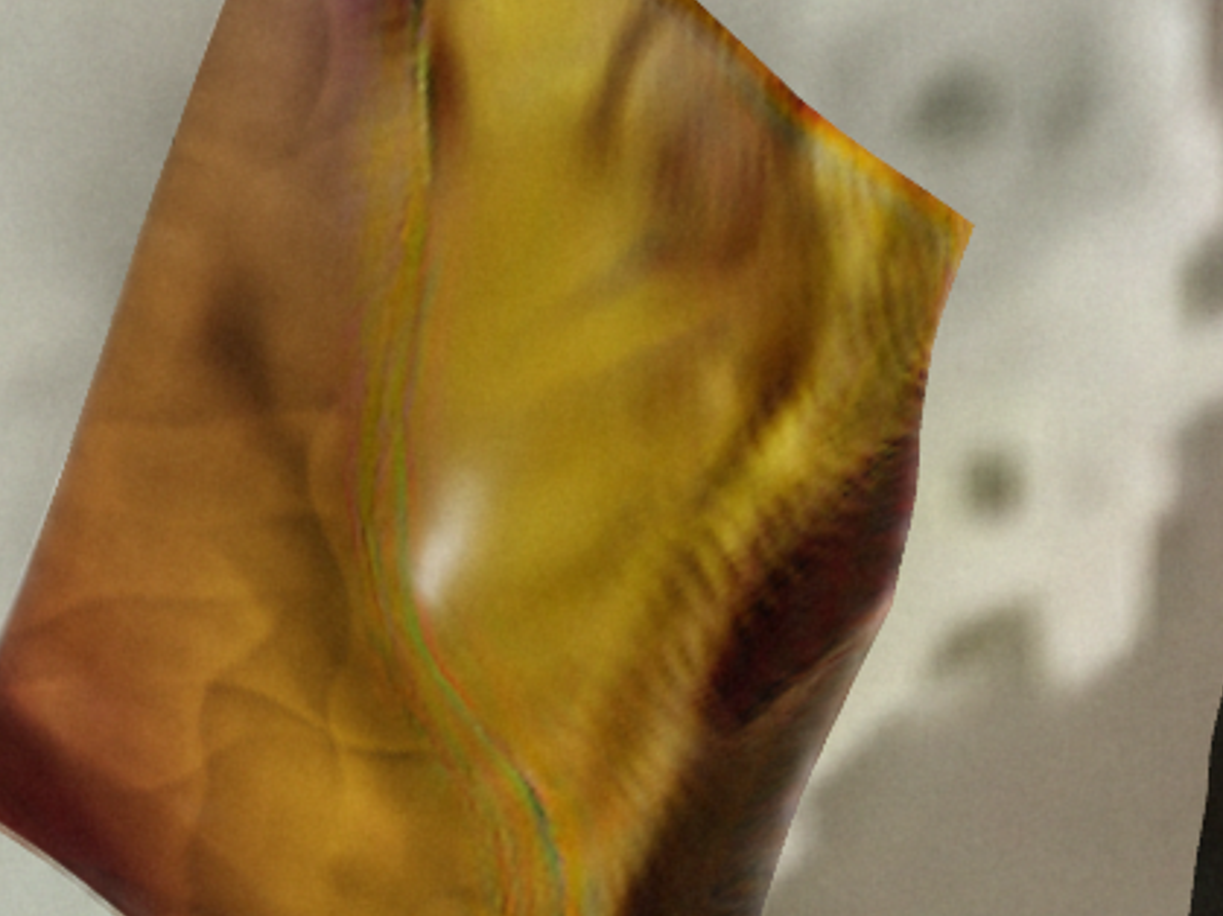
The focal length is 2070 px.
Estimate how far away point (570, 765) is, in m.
0.158
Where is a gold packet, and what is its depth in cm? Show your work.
Location: (506, 681)
Endpoints: (84, 401), (854, 682)
Apparent span = √((854 - 84)² + (682 - 401)²) = 820 px
Actual span ≈ 6.5 cm
Distance from the camera = focal length × actual span / apparent span = 2070 × 6.5 / 820 = 16.4 cm
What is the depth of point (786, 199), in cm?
14.7
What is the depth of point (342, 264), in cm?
15.2
